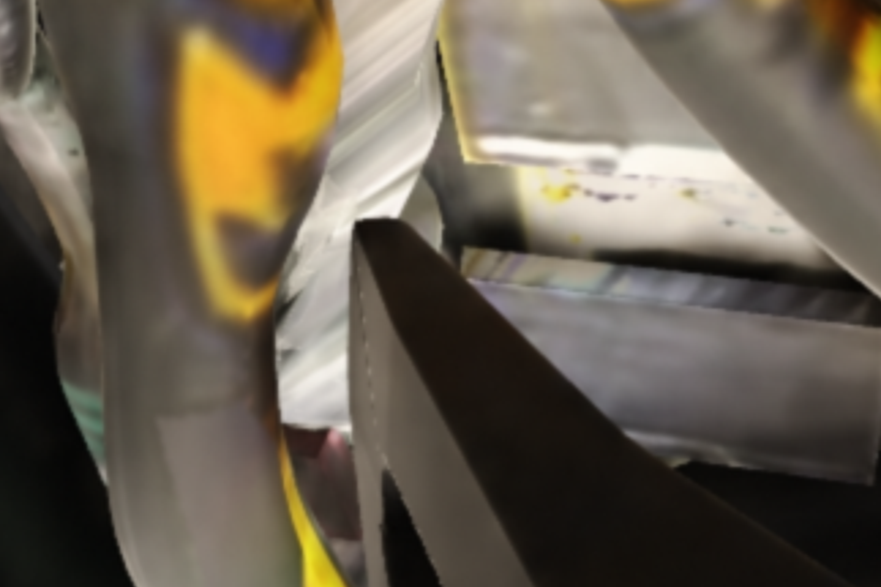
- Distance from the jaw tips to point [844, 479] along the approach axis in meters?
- 0.014 m
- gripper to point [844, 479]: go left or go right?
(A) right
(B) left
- (A)
